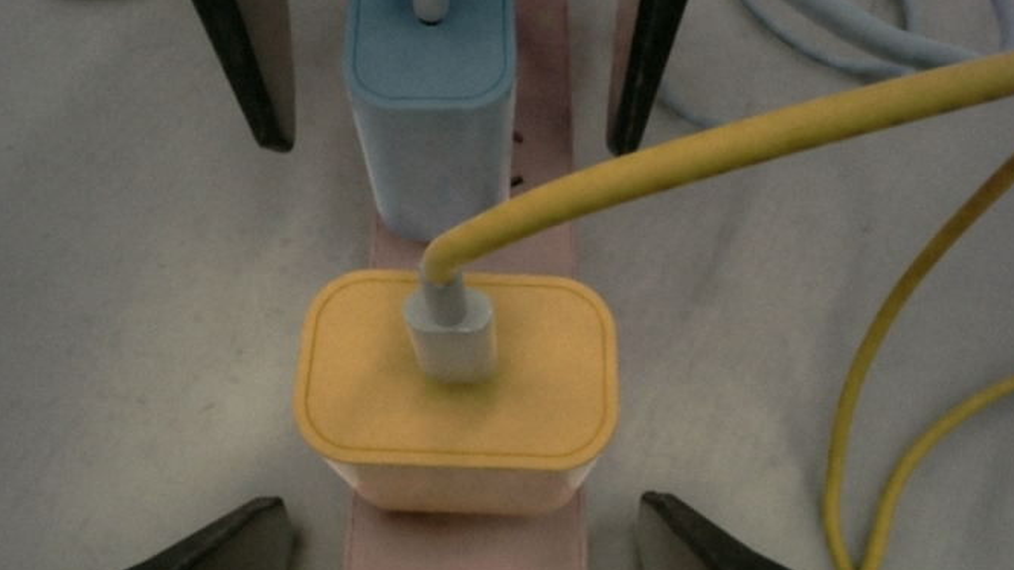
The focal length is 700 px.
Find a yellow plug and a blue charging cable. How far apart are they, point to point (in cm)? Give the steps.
Yellow plug: at (552, 331), depth ≈ 9.6 cm
Blue charging cable: at (880, 44), depth ≈ 7.9 cm
Gap across the image ≈ 4.8 cm
Depth gap = 9.6 - 7.9 = 1.7 cm
Straight-line distance = √(gap across the image² + depth gap²) = √(4.8² + 1.7²) = 5.1 cm
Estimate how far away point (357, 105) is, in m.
0.11
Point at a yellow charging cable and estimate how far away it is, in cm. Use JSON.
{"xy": [554, 209], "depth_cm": 5.3}
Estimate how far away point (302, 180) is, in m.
0.19
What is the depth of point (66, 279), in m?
0.17
